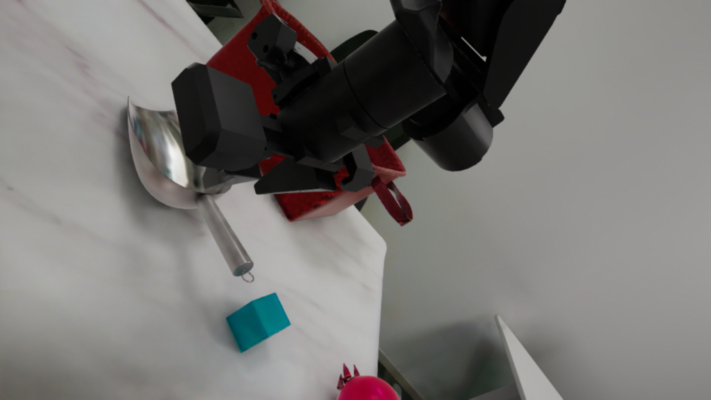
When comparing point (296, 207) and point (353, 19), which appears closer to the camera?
point (296, 207)

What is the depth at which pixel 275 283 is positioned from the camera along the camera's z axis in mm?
456

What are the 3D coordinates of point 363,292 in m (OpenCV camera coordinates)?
(0.015, 0.174, 0.645)

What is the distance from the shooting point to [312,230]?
0.620 meters

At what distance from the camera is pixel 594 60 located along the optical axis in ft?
4.234

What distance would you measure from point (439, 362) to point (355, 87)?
1991 mm

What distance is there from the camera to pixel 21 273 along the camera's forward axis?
24.3 cm

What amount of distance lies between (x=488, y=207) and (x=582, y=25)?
2.539ft

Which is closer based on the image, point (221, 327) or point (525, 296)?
point (221, 327)

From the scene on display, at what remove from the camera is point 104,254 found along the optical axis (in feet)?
0.970

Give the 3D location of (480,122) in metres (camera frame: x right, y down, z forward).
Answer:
(0.096, -0.059, 0.262)

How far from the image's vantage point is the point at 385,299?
1.797m

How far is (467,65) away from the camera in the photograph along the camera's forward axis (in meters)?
0.227

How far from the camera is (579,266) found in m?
1.582

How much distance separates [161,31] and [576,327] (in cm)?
202.9

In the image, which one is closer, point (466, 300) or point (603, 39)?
point (603, 39)

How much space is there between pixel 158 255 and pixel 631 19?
164.6cm
